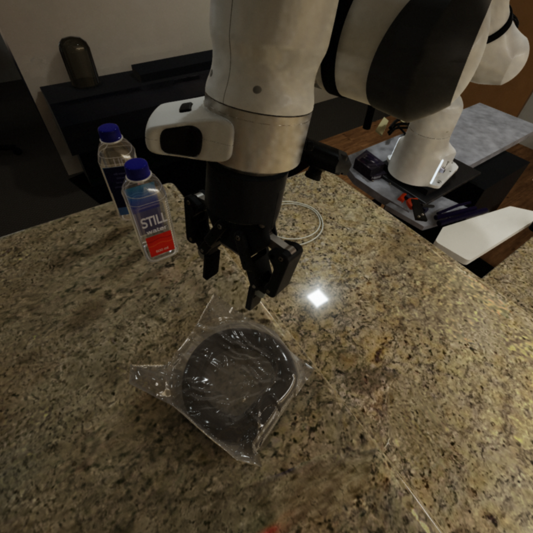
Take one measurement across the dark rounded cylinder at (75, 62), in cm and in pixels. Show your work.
Actual size: about 15.2 cm
Edge pixels: (65, 66), (92, 57)
Apparent size = sqrt((92 - 65)^2 + (66 - 57)^2) = 28 px
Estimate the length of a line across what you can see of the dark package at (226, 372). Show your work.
Actual size: about 14.6 cm
Edge pixels: (191, 422), (261, 324)
Apparent size = sqrt((261 - 191)^2 + (422 - 324)^2) = 120 px
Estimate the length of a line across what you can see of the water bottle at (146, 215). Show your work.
Actual size: about 5.9 cm
Edge pixels: (131, 221), (169, 208)
Apparent size = sqrt((169 - 131)^2 + (221 - 208)^2) = 40 px
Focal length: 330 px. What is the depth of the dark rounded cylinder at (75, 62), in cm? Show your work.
Distance from the camera = focal length * actual size / apparent size = 330 * 15.2 / 28 = 179.1 cm
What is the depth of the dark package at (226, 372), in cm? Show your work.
Distance from the camera = focal length * actual size / apparent size = 330 * 14.6 / 120 = 40.1 cm
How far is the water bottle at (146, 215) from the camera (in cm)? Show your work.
Distance from the camera = focal length * actual size / apparent size = 330 * 5.9 / 40 = 48.7 cm
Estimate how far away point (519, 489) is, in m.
0.45
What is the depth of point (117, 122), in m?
1.90
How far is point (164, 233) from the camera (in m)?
0.52
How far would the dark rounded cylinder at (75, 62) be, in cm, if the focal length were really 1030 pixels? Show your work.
Distance from the camera = focal length * actual size / apparent size = 1030 * 15.2 / 28 = 559.1 cm
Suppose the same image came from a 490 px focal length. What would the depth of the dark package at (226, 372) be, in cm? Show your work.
Distance from the camera = focal length * actual size / apparent size = 490 * 14.6 / 120 = 59.6 cm
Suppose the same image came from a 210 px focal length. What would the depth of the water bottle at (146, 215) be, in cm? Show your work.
Distance from the camera = focal length * actual size / apparent size = 210 * 5.9 / 40 = 31.0 cm
